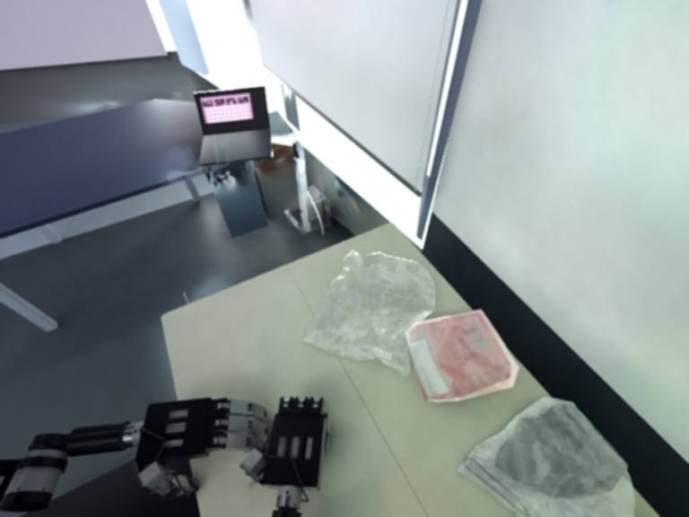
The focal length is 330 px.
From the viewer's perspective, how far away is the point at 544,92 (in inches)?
30.78

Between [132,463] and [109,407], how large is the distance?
124.6 cm

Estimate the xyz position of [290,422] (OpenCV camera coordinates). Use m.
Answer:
(-0.107, 0.321, 0.648)

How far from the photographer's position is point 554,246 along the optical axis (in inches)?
35.92

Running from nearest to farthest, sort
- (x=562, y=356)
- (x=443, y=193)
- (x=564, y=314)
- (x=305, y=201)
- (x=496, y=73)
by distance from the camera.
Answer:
(x=496, y=73)
(x=564, y=314)
(x=562, y=356)
(x=443, y=193)
(x=305, y=201)

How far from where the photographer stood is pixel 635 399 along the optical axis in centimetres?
86.5

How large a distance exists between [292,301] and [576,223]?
78.5 cm

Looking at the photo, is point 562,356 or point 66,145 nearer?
point 562,356

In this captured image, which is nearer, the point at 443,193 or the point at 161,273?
the point at 443,193

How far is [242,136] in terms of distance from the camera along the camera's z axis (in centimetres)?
166.1

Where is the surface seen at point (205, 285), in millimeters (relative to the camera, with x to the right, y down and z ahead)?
(-827, 163, 1969)

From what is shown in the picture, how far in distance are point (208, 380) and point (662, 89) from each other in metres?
1.128

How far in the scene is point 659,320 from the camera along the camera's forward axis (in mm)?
740

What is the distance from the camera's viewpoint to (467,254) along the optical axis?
128.2 centimetres

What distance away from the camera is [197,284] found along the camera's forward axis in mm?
1974

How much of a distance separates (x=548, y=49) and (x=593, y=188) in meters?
0.329

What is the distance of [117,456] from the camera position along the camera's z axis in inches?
55.61
